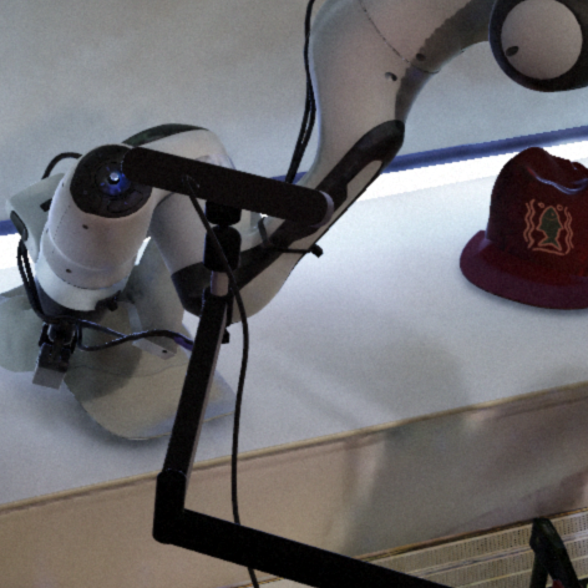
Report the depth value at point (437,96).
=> About 308cm.
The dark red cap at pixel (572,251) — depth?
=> About 302cm.
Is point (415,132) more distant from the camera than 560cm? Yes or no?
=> No.
